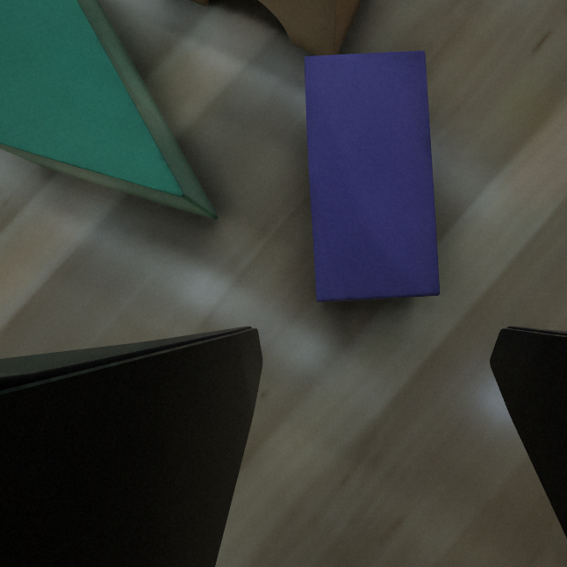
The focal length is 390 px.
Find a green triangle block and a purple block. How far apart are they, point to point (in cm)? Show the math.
Green triangle block: at (34, 41), depth ≈ 12.0 cm
Purple block: at (344, 118), depth ≈ 11.9 cm
Offset across the image ≈ 9.7 cm
Depth offset = 12.0 - 11.9 = 0.1 cm
Straight-line distance = sqrt(offset across the image^2 + depth offset^2) = sqrt(9.7^2 + 0.1^2) = 9.7 cm
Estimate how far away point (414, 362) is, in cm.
15.3
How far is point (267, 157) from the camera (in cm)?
15.6
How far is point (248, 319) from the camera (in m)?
0.15
